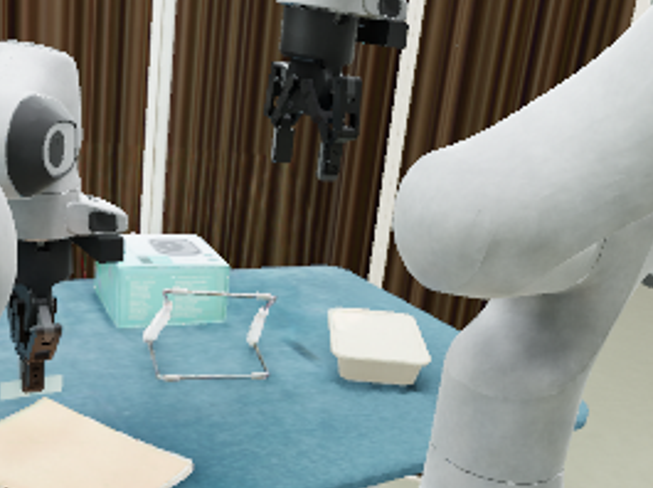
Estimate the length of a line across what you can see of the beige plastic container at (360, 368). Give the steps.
Physical span ≈ 10.8 cm
Opposite edges: (340, 367), (416, 376)
Span in the image = √((416 - 340)² + (376 - 367)²) = 77 px
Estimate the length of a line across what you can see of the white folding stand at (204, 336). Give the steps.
Physical span ≈ 16.1 cm
Opposite edges: (145, 333), (258, 340)
Span in the image = √((258 - 145)² + (340 - 333)²) = 113 px
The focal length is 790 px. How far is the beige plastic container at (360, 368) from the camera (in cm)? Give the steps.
Distance from the camera = focal length · physical span / span in the image = 790 · 10.8 / 77 = 110.8 cm
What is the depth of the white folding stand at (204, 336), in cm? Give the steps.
Distance from the camera = focal length · physical span / span in the image = 790 · 16.1 / 113 = 112.6 cm
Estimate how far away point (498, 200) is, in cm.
48.8
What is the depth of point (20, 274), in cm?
76.5
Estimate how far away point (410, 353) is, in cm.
113.1
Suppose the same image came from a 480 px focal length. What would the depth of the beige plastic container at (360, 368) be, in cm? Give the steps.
Distance from the camera = focal length · physical span / span in the image = 480 · 10.8 / 77 = 67.3 cm
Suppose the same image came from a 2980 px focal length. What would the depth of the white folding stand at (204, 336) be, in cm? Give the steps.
Distance from the camera = focal length · physical span / span in the image = 2980 · 16.1 / 113 = 424.6 cm
